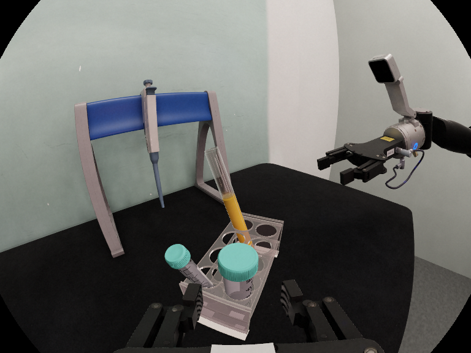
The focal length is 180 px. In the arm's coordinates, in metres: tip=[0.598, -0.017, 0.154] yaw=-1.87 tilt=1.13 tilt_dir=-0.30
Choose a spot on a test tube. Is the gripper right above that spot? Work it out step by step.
Test tube: pixel (214, 155)
Where the gripper would land: (239, 342)
Error right in the picture ≈ -0.028 m
Error up in the picture ≈ 0.146 m
Picture right, in the arm's axes = (cos(yaw), sin(yaw)) = (cos(-1.87), sin(-1.87)) = (-0.295, -0.956)
Picture up, in the arm's axes = (-sin(yaw), cos(yaw)) = (0.956, -0.295)
Move = error right × picture right + error up × picture up = -0.028 × (-0.295, -0.956) + 0.146 × (0.956, -0.295) = (0.148, -0.016) m
Target = tip + move = (0.598, -0.017) + (0.148, -0.016) = (0.746, -0.033) m
Distance to move = √(0.148² + (-0.016)²) = 0.149 m
Lined up (within 0.02 m)? 0.149 ≥ 0.02, so no
